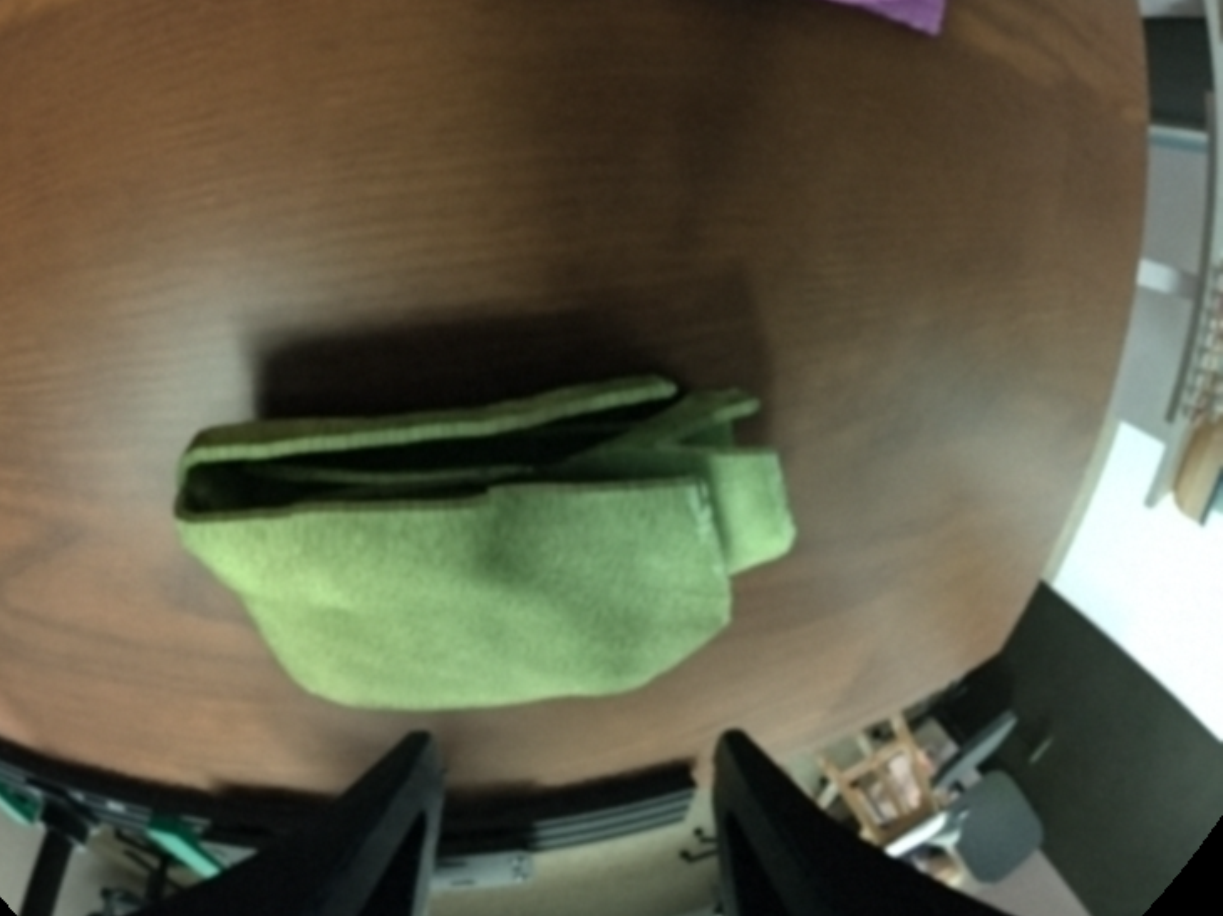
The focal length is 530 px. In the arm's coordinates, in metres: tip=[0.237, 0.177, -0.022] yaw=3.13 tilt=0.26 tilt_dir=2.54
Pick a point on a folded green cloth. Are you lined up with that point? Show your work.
Folded green cloth: pixel (399, 595)
Going straight down, the gripper lands at: (539, 610)
Gap right in the image ≈ -0.034 m
Gap up in the image ≈ 0.003 m
Image right, in the arm's axes = (cos(yaw), sin(yaw)) = (cos(3.13), sin(3.13)) = (-1.000, 0.012)
Image up, in the arm's axes = (-sin(yaw), cos(yaw)) = (-0.012, -1.000)
Move = gap right * image right + gap up * image up = -0.034 * (-1.000, 0.012) + 0.003 * (-0.012, -1.000) = (0.034, -0.003) m
New position = tip + move = (0.237, 0.177) + (0.034, -0.003) = (0.271, 0.174) m
Distance to move = sqrt(0.034^2 + (-0.003)^2) = 0.034 m
Lined up (within 0.02 m)? 0.034 >= 0.02, so no
